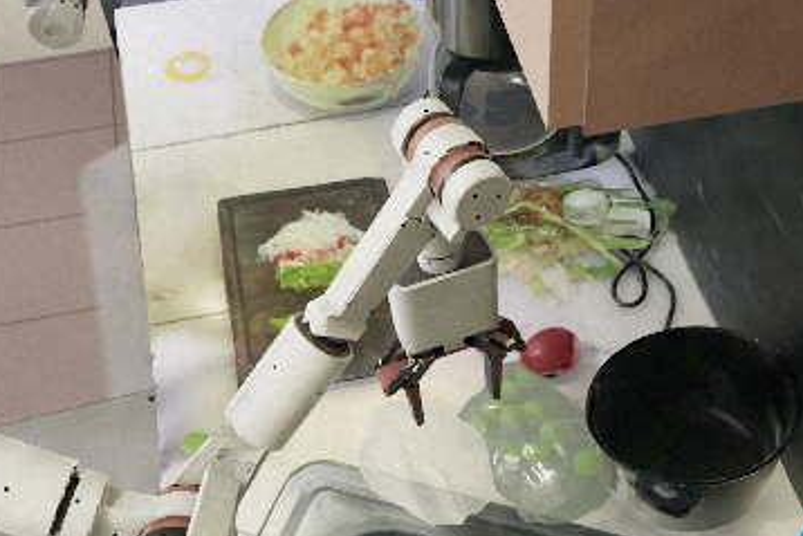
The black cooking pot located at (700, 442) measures 0.6 feet across.
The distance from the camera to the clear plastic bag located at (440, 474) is 3.8 feet.
